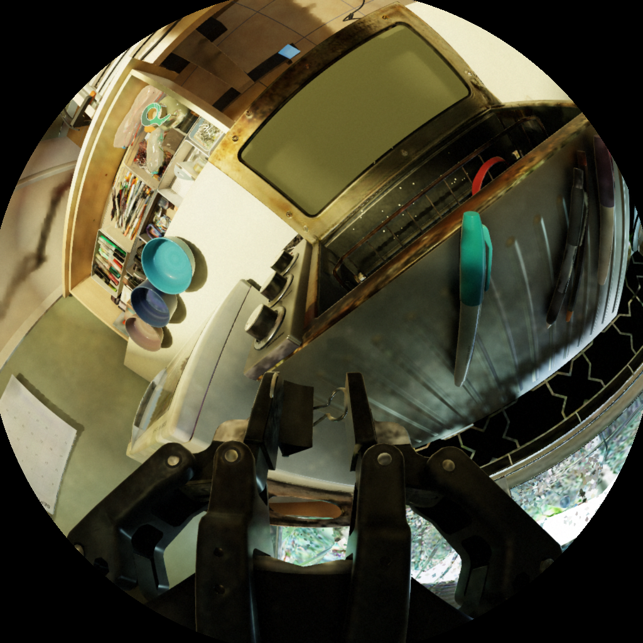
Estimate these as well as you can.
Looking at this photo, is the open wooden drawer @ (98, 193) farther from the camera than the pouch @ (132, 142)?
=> yes
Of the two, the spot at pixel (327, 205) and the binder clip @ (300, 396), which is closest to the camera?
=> Closer: the binder clip @ (300, 396)
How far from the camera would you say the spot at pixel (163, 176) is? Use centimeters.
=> Maybe 38.1 centimeters.
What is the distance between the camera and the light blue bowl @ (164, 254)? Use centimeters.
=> 36.3 centimeters from the camera.
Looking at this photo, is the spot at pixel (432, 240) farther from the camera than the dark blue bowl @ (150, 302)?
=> no
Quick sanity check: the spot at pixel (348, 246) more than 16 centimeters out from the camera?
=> yes
